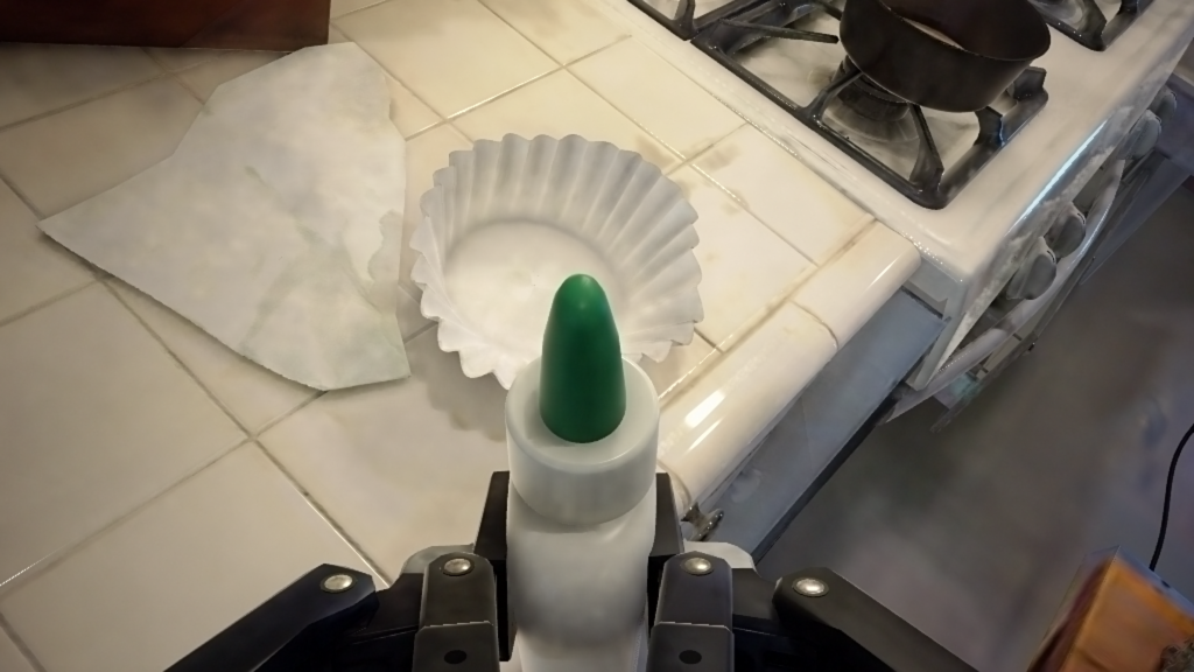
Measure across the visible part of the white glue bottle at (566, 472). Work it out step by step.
Real size: about 2.5 cm
Endpoints: (509, 472), (655, 472)
Apparent size = 655 - 509 = 146 px
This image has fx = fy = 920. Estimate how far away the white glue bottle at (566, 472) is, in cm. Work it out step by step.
Depth = focal length * real size / apparent size = 920 * 2.5 / 146 = 15.8 cm
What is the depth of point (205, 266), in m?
0.441
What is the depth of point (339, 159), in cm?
50.4
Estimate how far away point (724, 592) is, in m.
0.146
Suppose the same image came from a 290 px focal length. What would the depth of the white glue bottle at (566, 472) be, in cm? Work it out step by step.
Depth = focal length * real size / apparent size = 290 * 2.5 / 146 = 5.0 cm
